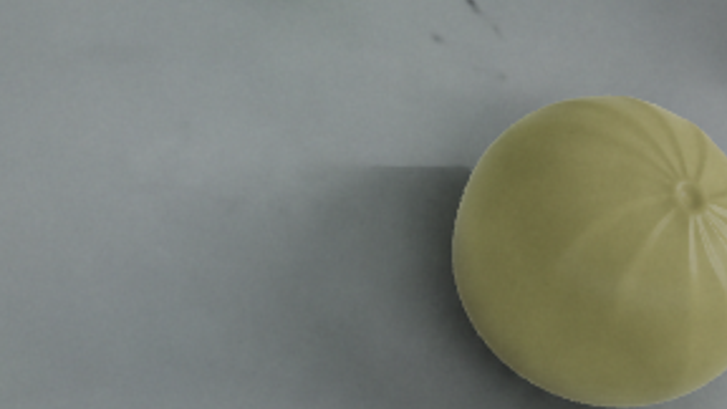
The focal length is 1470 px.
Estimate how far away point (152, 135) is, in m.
0.263
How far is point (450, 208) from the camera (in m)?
0.273
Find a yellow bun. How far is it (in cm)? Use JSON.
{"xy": [612, 304], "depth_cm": 23.5}
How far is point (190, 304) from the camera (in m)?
0.250
